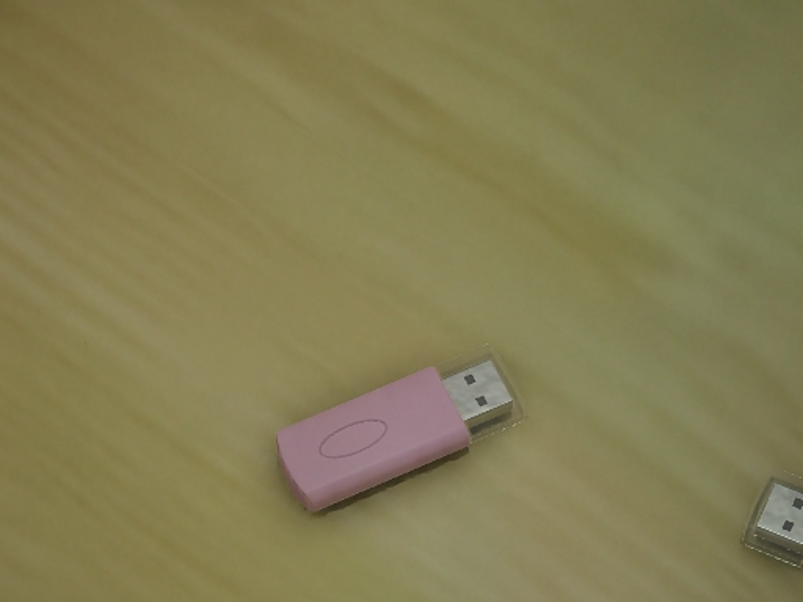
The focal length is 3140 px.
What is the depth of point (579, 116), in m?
0.75
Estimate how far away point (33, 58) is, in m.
0.76
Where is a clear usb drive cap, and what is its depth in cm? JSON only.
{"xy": [471, 372], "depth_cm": 70.5}
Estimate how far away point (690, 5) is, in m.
0.76
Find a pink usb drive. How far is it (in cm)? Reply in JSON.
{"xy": [369, 438], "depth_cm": 69.7}
